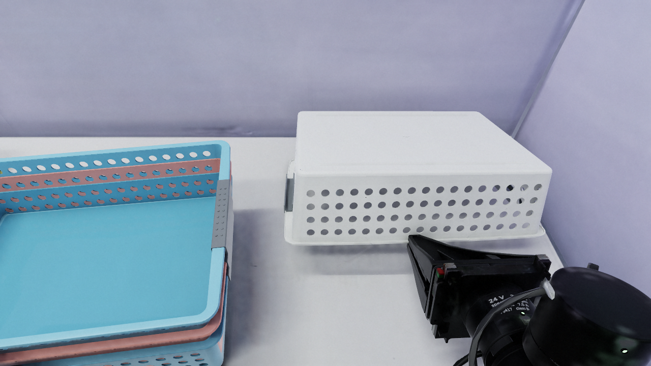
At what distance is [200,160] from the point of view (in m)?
0.43

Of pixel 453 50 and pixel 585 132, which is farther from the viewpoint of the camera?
pixel 453 50

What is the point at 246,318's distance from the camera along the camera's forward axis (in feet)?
1.34

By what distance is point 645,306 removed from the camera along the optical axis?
205 millimetres

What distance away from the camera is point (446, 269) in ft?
1.01

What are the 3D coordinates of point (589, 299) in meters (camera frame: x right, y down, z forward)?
(0.148, 0.065, 0.207)

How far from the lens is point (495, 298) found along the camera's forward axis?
292 mm

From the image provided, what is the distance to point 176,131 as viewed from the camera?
2.079 ft

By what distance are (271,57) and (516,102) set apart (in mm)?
403

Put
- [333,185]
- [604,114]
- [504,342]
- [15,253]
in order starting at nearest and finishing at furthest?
1. [504,342]
2. [333,185]
3. [15,253]
4. [604,114]

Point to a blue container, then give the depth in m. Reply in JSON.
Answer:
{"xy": [77, 288], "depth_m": 0.381}

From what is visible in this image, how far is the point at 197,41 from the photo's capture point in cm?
51.4

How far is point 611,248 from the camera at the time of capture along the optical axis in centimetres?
43.2

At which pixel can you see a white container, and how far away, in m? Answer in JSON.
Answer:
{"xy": [456, 153], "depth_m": 0.411}

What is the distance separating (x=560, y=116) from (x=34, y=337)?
646 mm

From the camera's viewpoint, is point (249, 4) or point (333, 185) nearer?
point (333, 185)

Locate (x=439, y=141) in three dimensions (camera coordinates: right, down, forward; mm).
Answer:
(136, -50, 441)

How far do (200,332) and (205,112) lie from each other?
40.3cm

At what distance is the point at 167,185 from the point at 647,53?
1.811 feet
